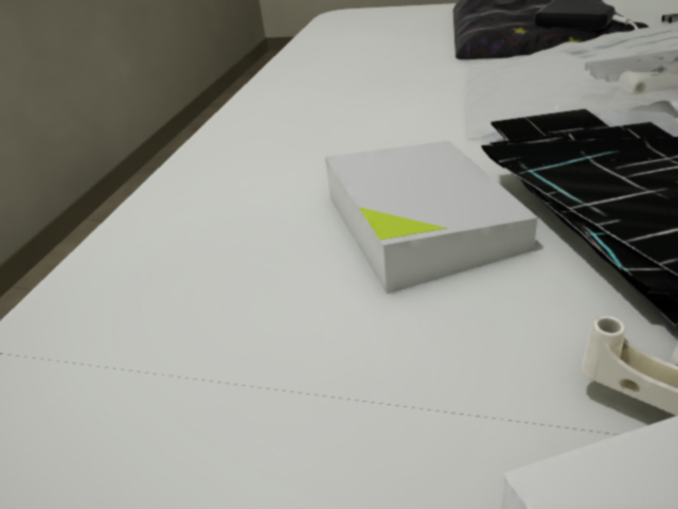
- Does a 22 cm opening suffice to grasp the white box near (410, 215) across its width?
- Yes.
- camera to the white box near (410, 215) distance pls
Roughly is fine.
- 40 cm.
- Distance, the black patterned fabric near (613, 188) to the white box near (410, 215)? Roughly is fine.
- 15 cm.
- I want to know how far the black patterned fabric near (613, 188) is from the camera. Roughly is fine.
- 41 cm.
